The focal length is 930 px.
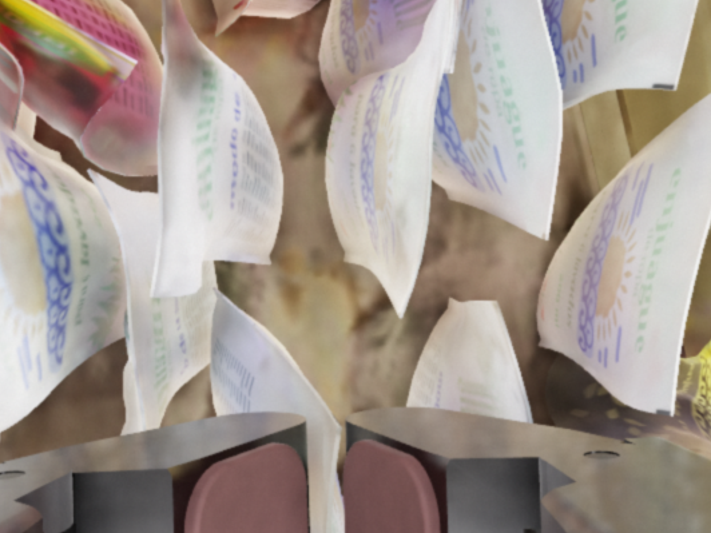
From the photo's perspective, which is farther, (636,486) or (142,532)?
(142,532)

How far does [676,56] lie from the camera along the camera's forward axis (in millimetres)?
262

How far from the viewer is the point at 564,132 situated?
0.451 meters

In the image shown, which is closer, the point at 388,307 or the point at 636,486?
the point at 636,486

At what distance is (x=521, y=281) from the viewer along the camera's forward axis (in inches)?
17.65

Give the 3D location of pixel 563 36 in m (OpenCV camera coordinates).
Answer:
(0.079, -0.087, 0.345)

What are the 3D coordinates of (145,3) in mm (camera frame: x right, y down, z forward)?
(-95, -119, 417)

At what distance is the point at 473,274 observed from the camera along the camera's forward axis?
1.457ft

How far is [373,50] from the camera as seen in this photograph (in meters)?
0.355

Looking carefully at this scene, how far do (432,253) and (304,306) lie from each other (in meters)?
0.066

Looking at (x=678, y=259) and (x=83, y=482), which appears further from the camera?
(x=678, y=259)

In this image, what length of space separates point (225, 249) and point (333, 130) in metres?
0.081

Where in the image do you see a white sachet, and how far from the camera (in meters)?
[227, 197], 0.301 meters

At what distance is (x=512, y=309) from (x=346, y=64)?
14.5cm

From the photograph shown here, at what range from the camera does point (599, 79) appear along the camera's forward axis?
0.313 m

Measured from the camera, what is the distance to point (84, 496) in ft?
0.456

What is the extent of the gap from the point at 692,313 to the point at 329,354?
0.575 feet

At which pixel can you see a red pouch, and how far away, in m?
[82,36], 0.231 m

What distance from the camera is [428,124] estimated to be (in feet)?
0.852
